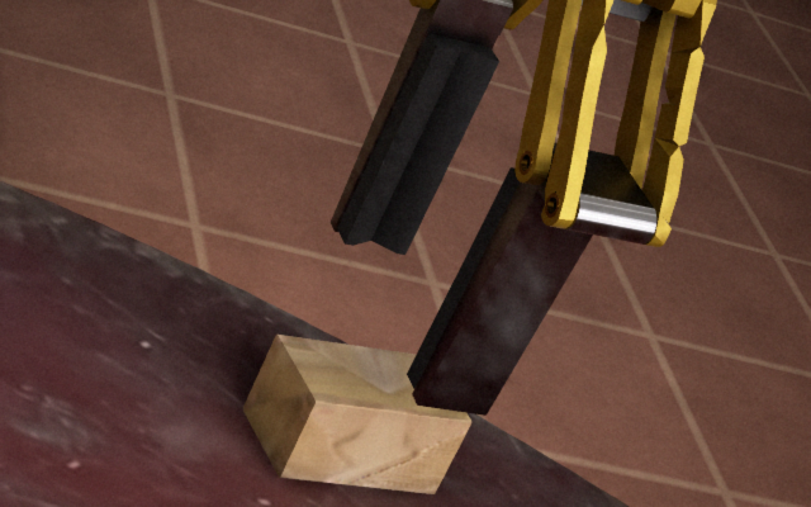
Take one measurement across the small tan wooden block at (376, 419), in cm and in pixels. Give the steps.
Physical size ≈ 6.4 cm
Edges: (245, 401), (466, 432)
Size in the image = √((466 - 245)² + (432 - 401)²) = 223 px
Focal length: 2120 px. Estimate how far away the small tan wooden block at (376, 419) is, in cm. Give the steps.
Distance = focal length × physical size / size in the image = 2120 × 6.4 / 223 = 60.8 cm
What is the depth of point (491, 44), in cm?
59.1
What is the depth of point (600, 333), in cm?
246.0
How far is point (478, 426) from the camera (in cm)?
66.1
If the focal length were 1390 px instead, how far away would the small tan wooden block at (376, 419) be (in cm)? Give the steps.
Distance = focal length × physical size / size in the image = 1390 × 6.4 / 223 = 39.9 cm
